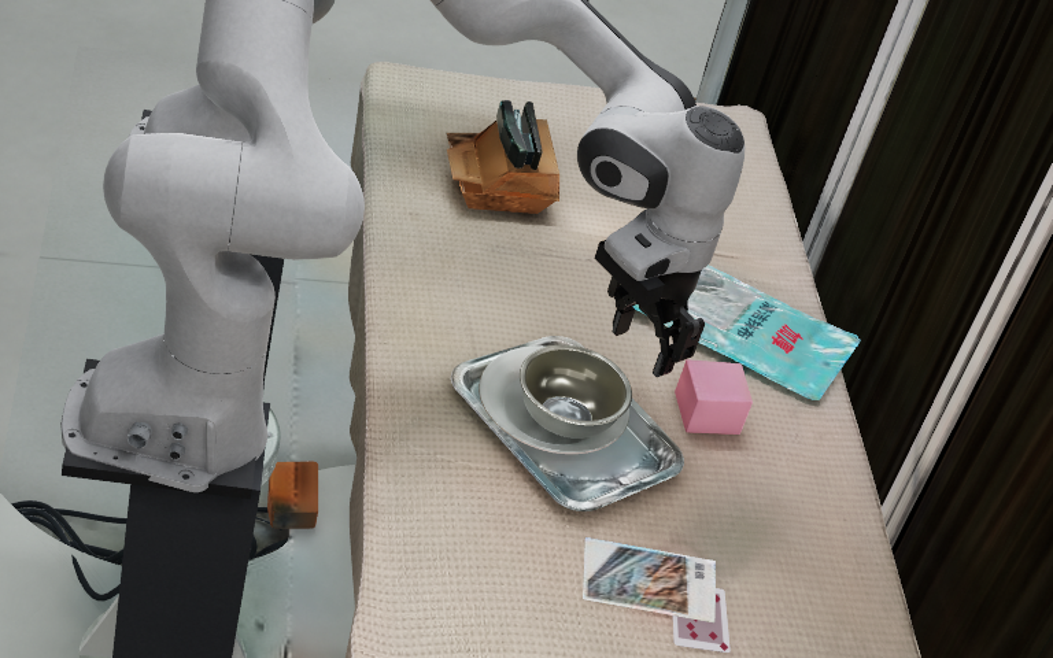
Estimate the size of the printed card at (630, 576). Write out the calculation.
Physical size ≈ 14.9 cm
Opposite edges: (584, 568), (715, 591)
Size in pixels = √((715 - 584)² + (591 - 568)²) = 133 px
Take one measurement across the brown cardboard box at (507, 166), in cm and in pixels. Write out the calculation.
Physical size ≈ 14.4 cm
Opposite edges: (451, 169), (557, 165)
Size in pixels = √((557 - 451)² + (169 - 165)²) = 106 px
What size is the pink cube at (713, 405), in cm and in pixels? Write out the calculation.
Physical size ≈ 8.7 cm
Opposite edges: (712, 433), (715, 362)
Size in pixels = √((715 - 712)² + (433 - 362)²) = 71 px
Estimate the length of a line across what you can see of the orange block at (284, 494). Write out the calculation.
Physical size ≈ 8.0 cm
Opposite edges: (267, 494), (317, 494)
Size in pixels = 317 - 267 = 50 px
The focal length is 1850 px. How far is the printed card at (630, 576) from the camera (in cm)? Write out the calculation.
Distance from the camera = focal length · physical size / size in pixels = 1850 · 14.9 / 133 = 207.3 cm
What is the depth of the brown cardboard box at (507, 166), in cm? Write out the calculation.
Distance from the camera = focal length · physical size / size in pixels = 1850 · 14.4 / 106 = 251.3 cm
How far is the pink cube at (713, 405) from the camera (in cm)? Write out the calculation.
Distance from the camera = focal length · physical size / size in pixels = 1850 · 8.7 / 71 = 226.7 cm
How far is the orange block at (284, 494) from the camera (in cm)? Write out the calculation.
Distance from the camera = focal length · physical size / size in pixels = 1850 · 8.0 / 50 = 296.0 cm
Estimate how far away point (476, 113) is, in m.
2.663
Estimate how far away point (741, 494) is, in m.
2.181
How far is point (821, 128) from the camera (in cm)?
301.0
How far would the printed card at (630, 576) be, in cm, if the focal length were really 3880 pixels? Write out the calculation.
Distance from the camera = focal length · physical size / size in pixels = 3880 · 14.9 / 133 = 434.7 cm
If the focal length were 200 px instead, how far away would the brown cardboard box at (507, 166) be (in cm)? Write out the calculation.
Distance from the camera = focal length · physical size / size in pixels = 200 · 14.4 / 106 = 27.2 cm
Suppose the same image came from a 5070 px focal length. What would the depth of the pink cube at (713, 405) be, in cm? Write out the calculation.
Distance from the camera = focal length · physical size / size in pixels = 5070 · 8.7 / 71 = 621.3 cm
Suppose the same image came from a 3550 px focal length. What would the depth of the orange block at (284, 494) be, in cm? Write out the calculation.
Distance from the camera = focal length · physical size / size in pixels = 3550 · 8.0 / 50 = 568.0 cm
